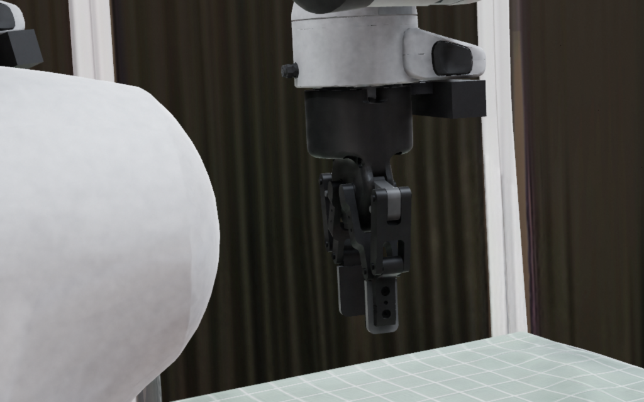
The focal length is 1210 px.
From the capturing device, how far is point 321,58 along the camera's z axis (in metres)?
0.81

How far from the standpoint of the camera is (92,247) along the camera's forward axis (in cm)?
33.9

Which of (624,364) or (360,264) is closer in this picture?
(360,264)

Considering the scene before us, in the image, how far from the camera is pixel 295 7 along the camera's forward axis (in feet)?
2.72

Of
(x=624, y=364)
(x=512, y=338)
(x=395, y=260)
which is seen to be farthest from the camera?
(x=512, y=338)

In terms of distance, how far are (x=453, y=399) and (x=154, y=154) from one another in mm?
1018

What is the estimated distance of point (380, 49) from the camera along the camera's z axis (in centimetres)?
80.5

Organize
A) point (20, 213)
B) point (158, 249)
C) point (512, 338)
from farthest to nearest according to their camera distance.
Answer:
1. point (512, 338)
2. point (158, 249)
3. point (20, 213)

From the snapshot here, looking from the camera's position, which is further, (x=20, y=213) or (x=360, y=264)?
(x=360, y=264)

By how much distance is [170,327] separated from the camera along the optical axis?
14.28 inches

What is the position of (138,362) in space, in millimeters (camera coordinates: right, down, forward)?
(-55, 48, 361)

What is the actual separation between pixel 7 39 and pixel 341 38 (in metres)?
0.24

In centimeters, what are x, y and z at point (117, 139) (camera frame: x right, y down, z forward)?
(-6.0, -1.8, 35.3)

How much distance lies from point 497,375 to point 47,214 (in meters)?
1.14

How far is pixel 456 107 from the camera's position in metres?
0.82

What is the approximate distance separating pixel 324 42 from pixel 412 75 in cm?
6.4

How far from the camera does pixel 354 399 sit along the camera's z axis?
1347 millimetres

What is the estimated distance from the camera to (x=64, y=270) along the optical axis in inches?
13.18

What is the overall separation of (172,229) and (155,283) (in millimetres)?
16

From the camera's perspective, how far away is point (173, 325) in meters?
0.36

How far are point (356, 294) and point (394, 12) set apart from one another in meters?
0.21

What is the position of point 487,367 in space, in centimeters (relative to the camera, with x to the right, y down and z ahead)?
(19.9, 20.0, 145.2)

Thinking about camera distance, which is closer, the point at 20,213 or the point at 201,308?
the point at 20,213
